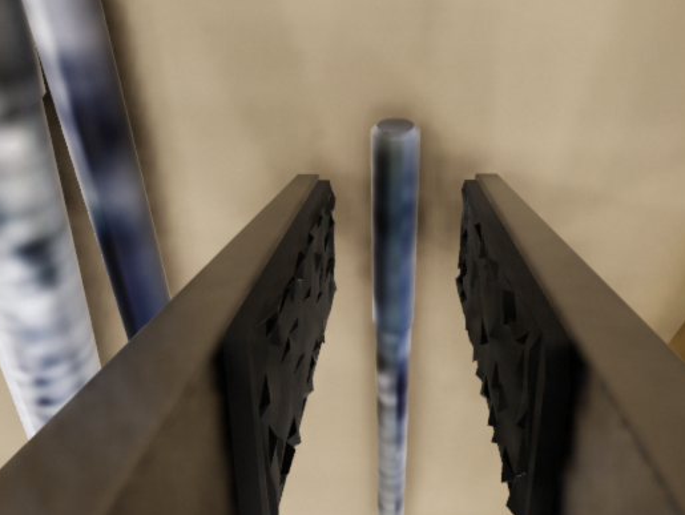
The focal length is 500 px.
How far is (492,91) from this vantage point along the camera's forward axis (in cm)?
8.1

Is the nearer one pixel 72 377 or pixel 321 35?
pixel 321 35

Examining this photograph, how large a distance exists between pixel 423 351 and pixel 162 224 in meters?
0.065

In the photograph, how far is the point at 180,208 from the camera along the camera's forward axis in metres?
0.102

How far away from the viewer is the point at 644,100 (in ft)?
0.261

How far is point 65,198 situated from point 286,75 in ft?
0.172

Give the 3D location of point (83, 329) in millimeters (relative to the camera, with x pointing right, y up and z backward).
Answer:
(-54, -14, -112)

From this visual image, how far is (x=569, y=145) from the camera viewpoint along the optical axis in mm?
86

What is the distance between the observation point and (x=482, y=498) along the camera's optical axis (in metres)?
0.160

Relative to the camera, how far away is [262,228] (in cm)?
6.3

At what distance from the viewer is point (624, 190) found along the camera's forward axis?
0.297 feet

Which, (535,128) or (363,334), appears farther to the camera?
(363,334)

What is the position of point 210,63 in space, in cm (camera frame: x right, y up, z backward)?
(-2.2, 3.3, -8.3)

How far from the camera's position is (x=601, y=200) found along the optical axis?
0.302 feet

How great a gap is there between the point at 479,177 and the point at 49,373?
94 mm

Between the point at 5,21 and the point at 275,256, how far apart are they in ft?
0.174

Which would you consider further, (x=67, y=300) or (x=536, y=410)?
(x=67, y=300)

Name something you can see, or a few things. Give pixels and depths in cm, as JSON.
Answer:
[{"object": "thin dark pen", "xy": [391, 343], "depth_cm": 10.9}, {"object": "slim pen", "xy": [75, 8], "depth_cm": 7.2}]
